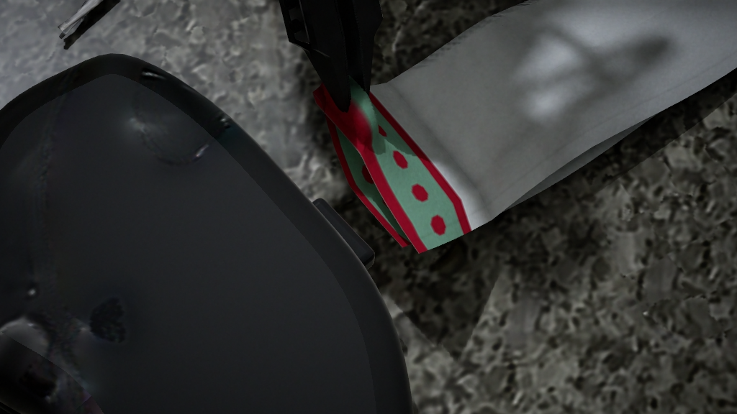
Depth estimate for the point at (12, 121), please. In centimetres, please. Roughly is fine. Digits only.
85
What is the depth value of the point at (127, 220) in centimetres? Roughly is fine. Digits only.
84
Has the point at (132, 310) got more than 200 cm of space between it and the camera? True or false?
False.
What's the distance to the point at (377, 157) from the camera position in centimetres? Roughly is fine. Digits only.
86
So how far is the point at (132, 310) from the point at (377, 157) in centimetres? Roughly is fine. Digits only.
12
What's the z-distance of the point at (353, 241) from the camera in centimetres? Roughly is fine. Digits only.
86
